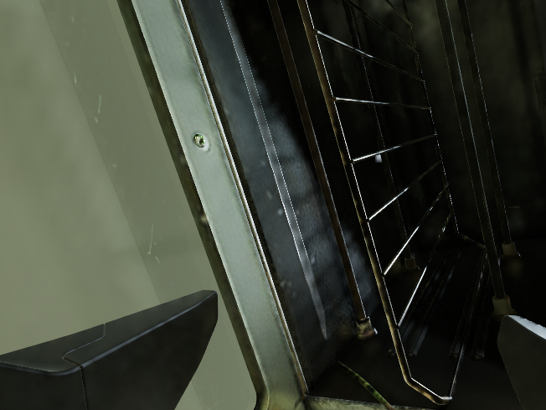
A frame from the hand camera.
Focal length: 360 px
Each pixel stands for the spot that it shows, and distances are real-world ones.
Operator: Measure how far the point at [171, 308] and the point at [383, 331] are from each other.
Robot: 21.5 centimeters
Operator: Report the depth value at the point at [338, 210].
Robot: Looks like 29.6 centimeters.
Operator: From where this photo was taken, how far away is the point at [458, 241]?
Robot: Around 39.0 centimeters.
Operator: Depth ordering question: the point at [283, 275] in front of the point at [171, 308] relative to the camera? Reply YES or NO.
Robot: NO
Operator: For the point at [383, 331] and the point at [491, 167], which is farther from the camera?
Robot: The more distant is the point at [491, 167].
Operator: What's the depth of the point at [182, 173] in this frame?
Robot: Roughly 18.8 centimeters.
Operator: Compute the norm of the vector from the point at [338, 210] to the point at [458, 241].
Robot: Roughly 19.3 centimeters in a straight line.
